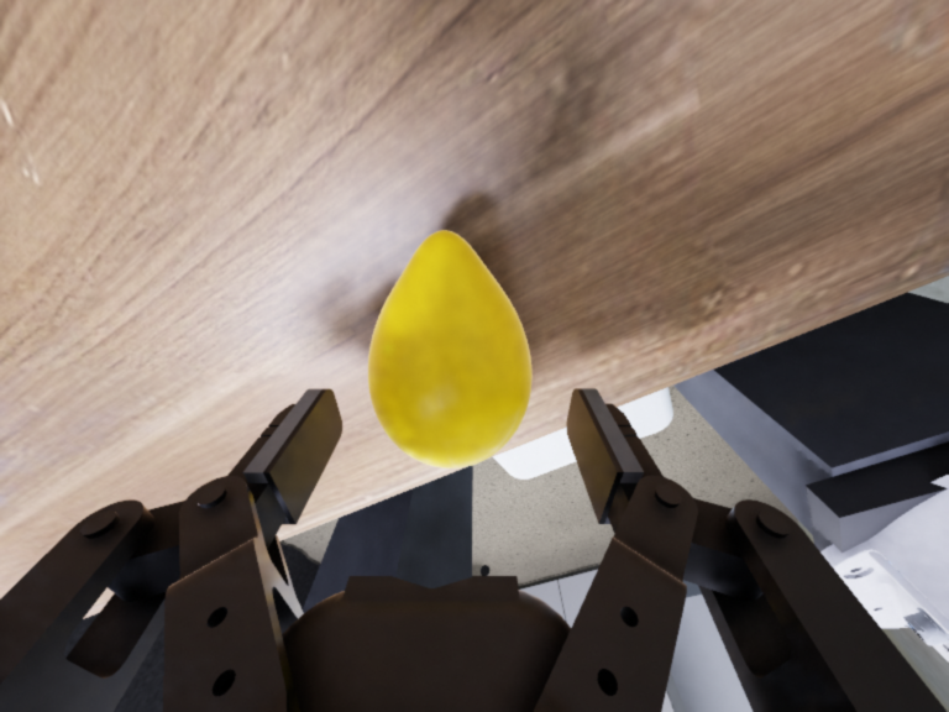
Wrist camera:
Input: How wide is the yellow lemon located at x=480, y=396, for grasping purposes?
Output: Around 54 mm, I'd say.
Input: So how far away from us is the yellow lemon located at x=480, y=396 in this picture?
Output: The depth is 87 mm.
